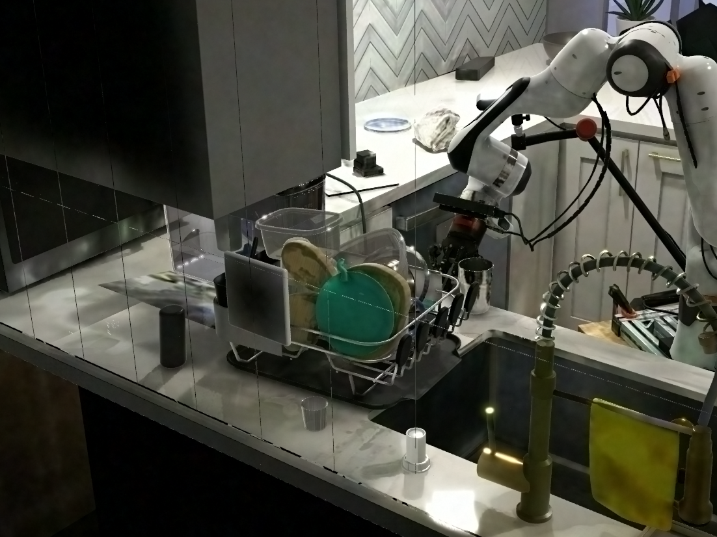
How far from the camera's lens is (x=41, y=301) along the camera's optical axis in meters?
2.20

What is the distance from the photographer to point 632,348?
1.95m

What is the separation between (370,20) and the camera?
3554 millimetres

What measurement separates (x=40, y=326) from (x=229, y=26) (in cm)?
84.3

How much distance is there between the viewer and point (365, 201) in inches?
106.82

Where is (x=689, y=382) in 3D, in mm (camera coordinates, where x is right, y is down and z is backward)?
(571, 197, -1832)

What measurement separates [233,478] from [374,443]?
0.29 m

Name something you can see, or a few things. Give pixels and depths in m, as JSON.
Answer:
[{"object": "black cylinder", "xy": [172, 351], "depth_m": 1.901}, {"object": "yellow cloth", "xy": [631, 446], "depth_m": 1.386}, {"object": "clear cup", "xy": [319, 405], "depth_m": 1.736}, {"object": "grey faucet hose", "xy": [712, 394], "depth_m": 1.303}]

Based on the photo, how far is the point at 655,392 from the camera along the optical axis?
1.86m

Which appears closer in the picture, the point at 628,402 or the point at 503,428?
the point at 628,402

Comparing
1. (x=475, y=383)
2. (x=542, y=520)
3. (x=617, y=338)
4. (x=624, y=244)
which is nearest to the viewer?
(x=542, y=520)

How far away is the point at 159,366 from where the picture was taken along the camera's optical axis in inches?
75.90

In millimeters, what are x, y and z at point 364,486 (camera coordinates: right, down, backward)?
(8, 322, -1575)

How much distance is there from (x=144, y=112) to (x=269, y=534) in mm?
735

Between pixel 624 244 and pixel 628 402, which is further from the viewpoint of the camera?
pixel 624 244

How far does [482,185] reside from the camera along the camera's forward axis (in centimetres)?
229.7

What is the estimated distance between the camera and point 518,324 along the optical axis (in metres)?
2.05

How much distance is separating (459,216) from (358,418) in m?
0.68
